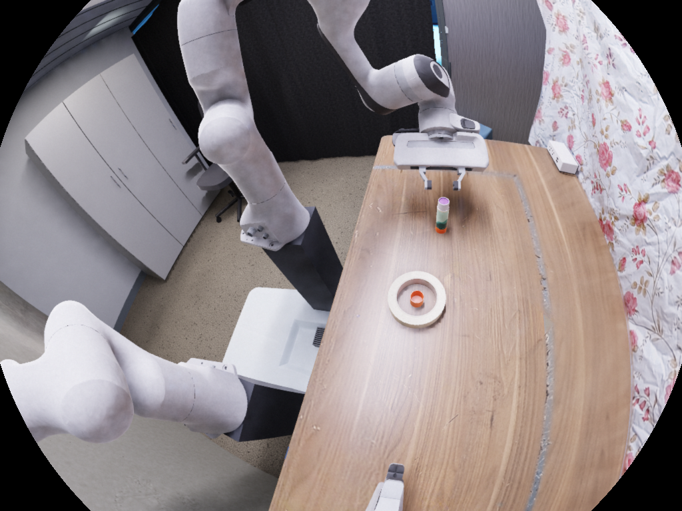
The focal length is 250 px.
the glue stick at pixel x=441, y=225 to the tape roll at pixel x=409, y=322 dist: 23.6 cm
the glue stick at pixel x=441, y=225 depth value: 52.5 cm
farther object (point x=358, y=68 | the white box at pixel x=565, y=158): The white box at pixel x=565, y=158
